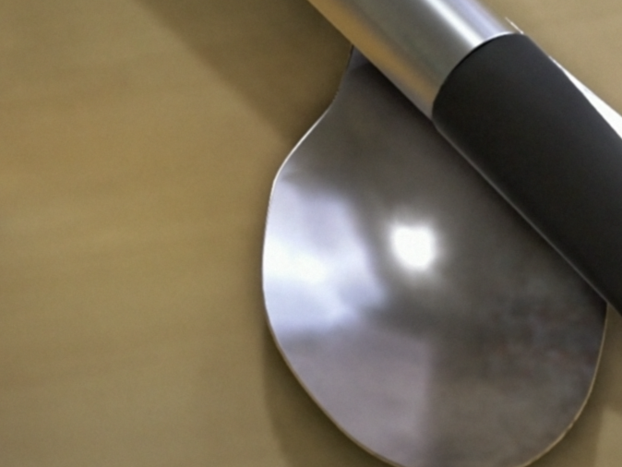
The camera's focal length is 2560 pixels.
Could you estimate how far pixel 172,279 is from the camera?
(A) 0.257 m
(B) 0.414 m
B

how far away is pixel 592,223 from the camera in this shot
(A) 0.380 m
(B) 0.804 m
A

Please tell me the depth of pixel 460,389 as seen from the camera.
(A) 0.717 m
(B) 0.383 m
B

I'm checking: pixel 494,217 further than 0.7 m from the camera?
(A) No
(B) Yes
A

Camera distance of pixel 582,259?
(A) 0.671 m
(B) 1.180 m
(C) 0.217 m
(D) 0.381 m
D

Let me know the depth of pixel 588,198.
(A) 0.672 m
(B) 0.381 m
B

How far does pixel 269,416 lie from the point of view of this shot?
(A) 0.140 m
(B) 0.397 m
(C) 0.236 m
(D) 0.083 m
B

